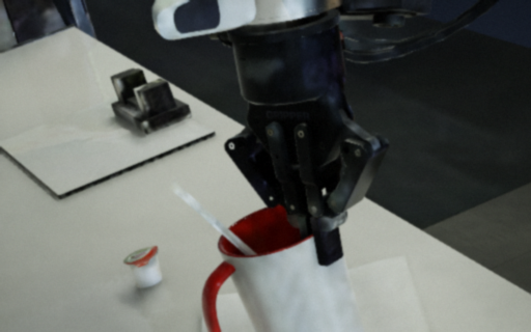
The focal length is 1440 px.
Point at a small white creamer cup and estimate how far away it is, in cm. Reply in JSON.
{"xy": [145, 271], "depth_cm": 132.0}
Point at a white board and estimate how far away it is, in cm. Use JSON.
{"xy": [102, 151], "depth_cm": 172.5}
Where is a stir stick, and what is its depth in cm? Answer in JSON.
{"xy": [246, 252], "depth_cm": 107.3}
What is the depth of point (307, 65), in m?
0.96
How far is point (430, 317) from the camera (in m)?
1.12
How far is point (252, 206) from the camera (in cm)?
144.4
